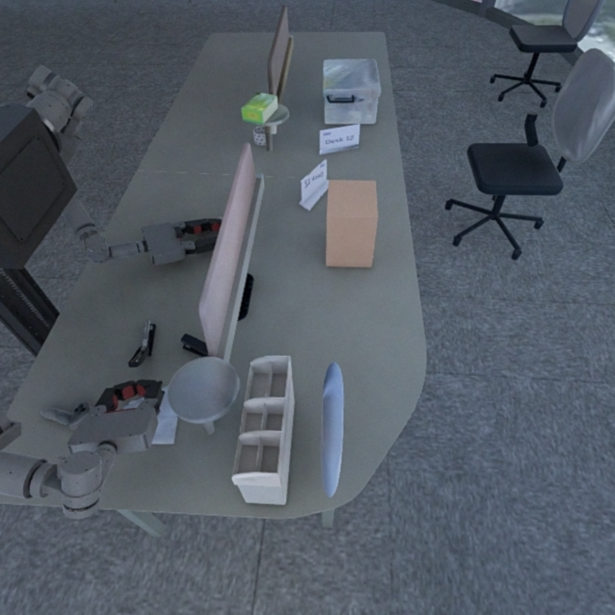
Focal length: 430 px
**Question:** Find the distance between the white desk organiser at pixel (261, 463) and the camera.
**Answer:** 0.98 metres

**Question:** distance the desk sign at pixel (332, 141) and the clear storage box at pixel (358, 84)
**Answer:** 0.33 metres

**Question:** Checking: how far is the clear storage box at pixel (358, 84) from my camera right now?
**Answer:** 2.08 metres

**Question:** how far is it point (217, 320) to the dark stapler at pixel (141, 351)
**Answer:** 0.33 metres

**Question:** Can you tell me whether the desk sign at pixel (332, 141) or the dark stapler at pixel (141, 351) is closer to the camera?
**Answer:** The dark stapler

